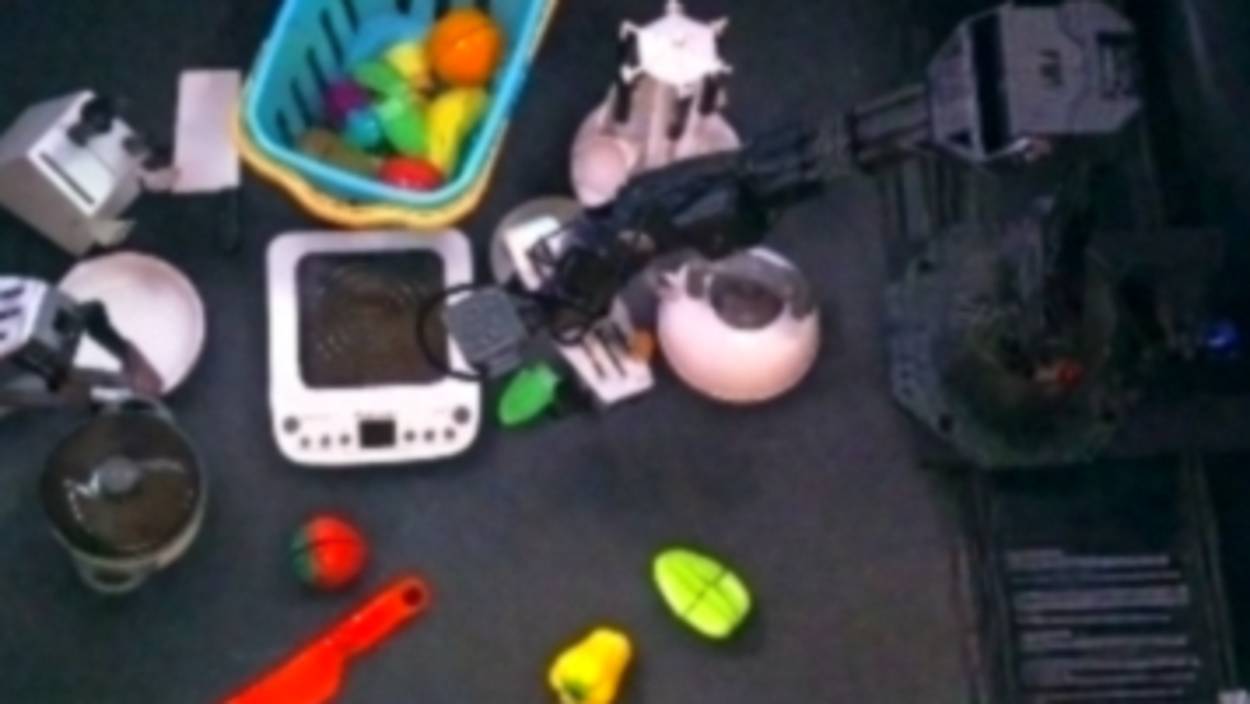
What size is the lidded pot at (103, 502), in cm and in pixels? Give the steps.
Real span ≈ 11.5 cm
Edges: (66, 542), (181, 427)
Span in the image = √((181 - 66)² + (542 - 427)²) = 163 px
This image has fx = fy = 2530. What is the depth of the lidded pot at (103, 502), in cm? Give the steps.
Distance from the camera = focal length × real span / span in the image = 2530 × 11.5 / 163 = 178.5 cm
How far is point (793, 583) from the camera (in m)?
1.90
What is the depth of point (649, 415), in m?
1.93
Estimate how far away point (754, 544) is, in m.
1.91
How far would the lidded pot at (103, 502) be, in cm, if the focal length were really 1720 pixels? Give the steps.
Distance from the camera = focal length × real span / span in the image = 1720 × 11.5 / 163 = 121.3 cm
